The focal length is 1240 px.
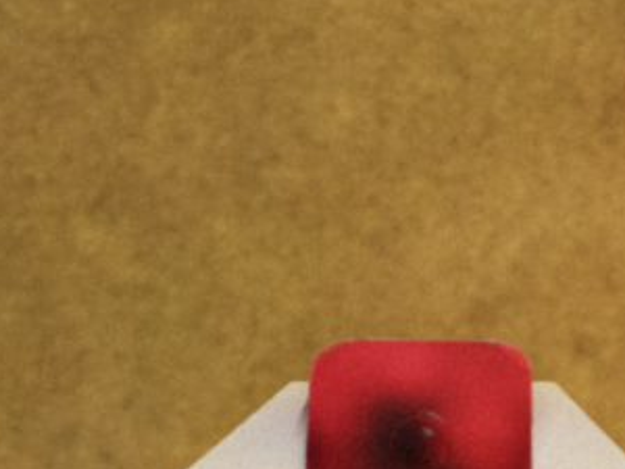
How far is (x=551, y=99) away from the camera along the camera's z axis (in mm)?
314

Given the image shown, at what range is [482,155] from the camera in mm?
310

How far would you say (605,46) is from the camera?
0.32 metres

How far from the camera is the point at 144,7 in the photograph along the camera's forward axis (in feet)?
1.09

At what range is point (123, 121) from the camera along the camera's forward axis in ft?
1.06

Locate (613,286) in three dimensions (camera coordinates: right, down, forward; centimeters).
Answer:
(7.3, 1.3, 29.5)

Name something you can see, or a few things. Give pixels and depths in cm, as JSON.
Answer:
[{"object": "red block", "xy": [411, 430], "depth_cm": 17.7}]

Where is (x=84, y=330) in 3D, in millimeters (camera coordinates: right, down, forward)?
(-54, 23, 303)

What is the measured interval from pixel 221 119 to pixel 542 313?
95 millimetres

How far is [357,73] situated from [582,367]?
3.76 inches

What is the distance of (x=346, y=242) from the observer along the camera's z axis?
30.5cm

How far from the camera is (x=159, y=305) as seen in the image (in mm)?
303

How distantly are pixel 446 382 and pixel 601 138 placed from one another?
0.489 feet

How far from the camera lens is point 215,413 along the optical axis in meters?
0.29
